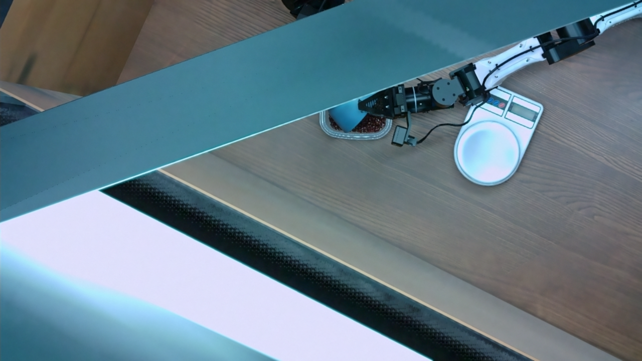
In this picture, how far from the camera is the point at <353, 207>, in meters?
Approximately 4.15 metres.

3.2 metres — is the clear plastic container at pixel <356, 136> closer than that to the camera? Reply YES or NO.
NO.

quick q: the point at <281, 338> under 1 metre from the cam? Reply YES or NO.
NO.

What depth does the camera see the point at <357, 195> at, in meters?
Approximately 4.15 metres.

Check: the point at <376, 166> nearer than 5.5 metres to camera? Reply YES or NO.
YES.

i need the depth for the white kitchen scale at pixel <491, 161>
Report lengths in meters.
Approximately 4.08 metres.

